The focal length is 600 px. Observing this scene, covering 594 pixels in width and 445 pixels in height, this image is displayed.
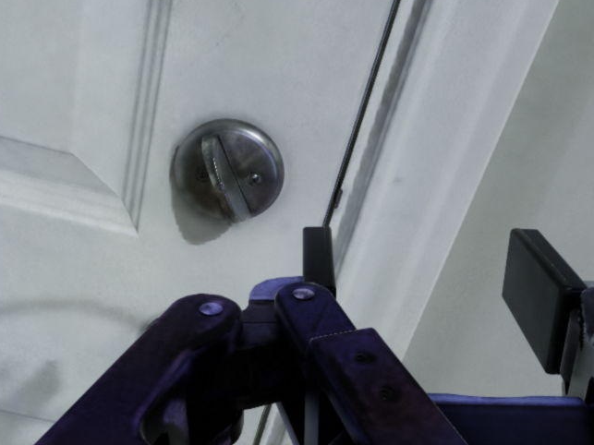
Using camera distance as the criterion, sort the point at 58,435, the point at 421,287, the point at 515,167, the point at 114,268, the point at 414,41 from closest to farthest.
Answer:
the point at 58,435 < the point at 414,41 < the point at 515,167 < the point at 421,287 < the point at 114,268

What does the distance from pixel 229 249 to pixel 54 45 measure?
152 millimetres

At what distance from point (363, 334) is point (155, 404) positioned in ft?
0.113

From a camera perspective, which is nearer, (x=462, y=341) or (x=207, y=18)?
(x=207, y=18)

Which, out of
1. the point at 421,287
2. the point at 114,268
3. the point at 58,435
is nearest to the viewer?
the point at 58,435

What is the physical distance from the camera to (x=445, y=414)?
9.3 cm

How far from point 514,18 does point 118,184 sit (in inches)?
9.46

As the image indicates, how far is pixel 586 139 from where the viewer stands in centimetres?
32.2

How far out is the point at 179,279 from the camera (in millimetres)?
385

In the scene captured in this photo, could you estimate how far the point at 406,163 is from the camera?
0.324 m

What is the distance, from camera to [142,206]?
36.1 cm

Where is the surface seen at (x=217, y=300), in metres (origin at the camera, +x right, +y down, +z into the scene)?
(-0.016, 0.016, 0.119)

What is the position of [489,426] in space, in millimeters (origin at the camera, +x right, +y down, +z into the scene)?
(29, 31, 90)

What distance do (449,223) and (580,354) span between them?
22.5 centimetres

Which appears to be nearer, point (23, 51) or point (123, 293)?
point (23, 51)

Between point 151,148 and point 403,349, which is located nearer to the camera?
point 151,148

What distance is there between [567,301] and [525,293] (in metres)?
0.020

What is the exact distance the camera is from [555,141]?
1.060ft

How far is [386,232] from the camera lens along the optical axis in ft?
1.130

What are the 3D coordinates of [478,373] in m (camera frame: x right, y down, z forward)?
(0.122, 0.101, 0.404)

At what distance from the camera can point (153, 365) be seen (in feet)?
0.324

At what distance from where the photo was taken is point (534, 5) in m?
0.278

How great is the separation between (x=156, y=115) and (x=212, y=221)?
0.072m
